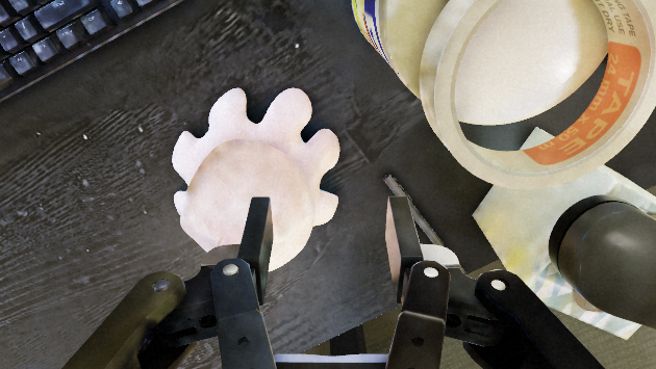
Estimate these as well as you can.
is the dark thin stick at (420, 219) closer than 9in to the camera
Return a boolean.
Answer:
False
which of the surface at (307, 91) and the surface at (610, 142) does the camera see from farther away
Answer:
The surface at (307, 91).
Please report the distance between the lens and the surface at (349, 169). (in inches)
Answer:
Approximately 17.9in.
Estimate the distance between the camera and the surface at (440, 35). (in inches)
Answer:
Approximately 7.3in.
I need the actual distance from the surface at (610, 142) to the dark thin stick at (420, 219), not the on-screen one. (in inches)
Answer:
Approximately 11.1in.
